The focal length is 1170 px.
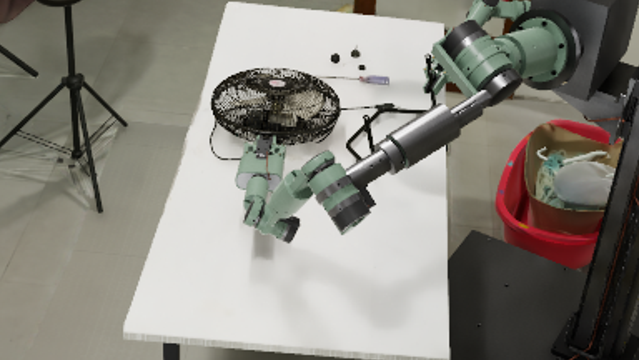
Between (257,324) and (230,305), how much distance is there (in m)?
0.073

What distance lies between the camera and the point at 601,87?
98.84 inches

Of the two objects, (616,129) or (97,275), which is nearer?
(616,129)

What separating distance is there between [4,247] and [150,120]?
840 millimetres

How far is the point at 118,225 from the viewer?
3.799m

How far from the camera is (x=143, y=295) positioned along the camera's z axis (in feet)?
7.643

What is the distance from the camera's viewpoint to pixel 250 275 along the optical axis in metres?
2.400

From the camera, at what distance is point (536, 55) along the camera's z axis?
2266 millimetres

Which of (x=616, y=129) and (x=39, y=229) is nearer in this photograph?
(x=616, y=129)

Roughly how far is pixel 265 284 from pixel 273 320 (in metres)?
0.109

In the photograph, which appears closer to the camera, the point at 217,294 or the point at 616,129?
the point at 217,294

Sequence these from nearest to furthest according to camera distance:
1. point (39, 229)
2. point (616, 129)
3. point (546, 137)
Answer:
point (616, 129) < point (39, 229) < point (546, 137)

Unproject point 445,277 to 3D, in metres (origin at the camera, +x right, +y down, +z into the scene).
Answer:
(0.263, 0.204, 2.437)

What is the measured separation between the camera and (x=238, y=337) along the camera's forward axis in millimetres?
2252

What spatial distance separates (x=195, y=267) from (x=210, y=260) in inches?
1.46

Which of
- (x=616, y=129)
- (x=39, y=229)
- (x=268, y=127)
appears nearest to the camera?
(x=616, y=129)

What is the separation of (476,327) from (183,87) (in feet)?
6.322

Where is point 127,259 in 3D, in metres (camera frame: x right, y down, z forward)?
(-0.597, 0.246, 3.669)

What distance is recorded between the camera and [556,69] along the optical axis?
2.333m

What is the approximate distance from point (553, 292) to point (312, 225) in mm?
876

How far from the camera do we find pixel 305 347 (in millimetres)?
2242

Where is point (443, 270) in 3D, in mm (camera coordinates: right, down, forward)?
(261, 191, 2455)

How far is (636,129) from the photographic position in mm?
2503
